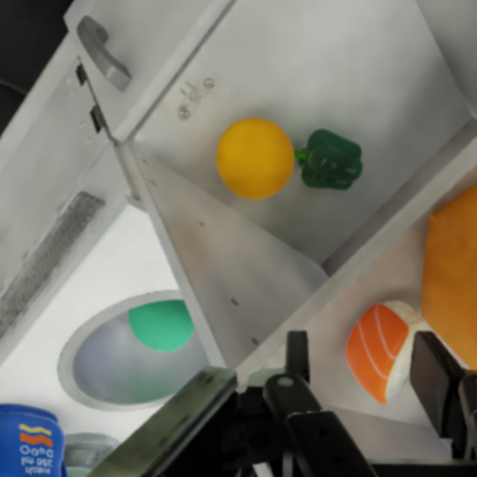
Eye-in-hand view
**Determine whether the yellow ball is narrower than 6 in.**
Yes.

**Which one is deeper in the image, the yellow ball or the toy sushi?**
That's the yellow ball.

